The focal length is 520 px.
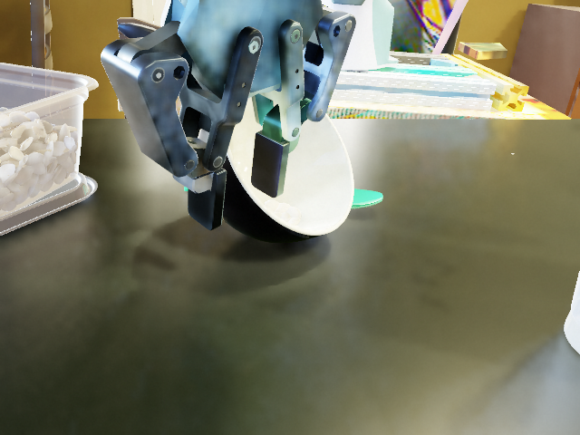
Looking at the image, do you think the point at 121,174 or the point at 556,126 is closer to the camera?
the point at 121,174

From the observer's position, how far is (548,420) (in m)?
0.23

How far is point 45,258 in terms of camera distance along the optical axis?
0.31 meters

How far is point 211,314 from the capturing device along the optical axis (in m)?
0.28

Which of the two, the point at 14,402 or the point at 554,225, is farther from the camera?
the point at 554,225

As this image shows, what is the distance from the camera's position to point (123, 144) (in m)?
0.49

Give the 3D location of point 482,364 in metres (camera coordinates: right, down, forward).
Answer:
(0.095, 0.073, 0.257)

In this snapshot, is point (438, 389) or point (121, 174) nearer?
point (438, 389)

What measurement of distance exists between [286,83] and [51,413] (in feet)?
0.59

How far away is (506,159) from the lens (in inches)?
21.39

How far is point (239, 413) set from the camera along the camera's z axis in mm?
217

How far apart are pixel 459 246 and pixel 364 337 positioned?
0.13 m

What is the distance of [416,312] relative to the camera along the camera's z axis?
29.1 centimetres

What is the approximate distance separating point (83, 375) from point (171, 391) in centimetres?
4.0

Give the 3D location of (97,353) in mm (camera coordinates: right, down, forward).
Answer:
(-90, 64, 242)

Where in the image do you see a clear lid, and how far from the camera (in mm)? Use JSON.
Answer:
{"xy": [53, 200], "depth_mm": 360}

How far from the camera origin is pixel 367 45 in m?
0.73

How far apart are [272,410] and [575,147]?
21.23 inches
